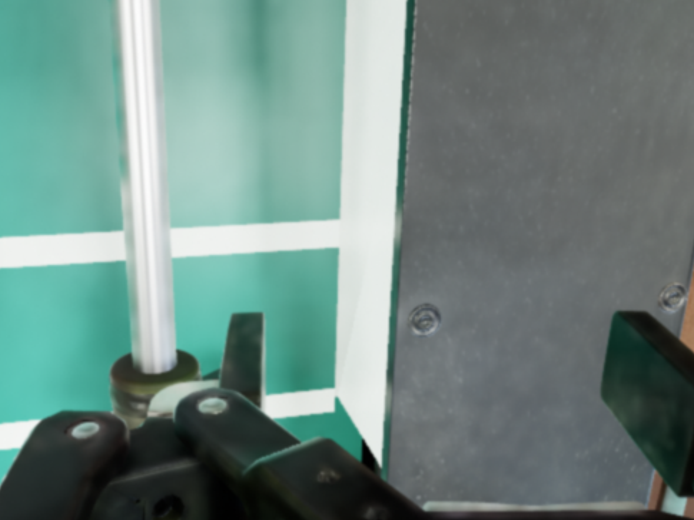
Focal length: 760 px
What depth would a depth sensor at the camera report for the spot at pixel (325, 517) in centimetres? 8.6 centimeters
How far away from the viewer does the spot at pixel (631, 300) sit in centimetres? 28.2 centimeters
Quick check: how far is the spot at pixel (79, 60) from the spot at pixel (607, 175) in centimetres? 20.8 centimeters
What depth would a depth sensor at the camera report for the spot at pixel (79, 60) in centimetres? 30.8 centimeters
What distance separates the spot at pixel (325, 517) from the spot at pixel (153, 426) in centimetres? 4.5 centimeters
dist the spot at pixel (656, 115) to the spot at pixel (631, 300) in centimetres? 6.6 centimeters
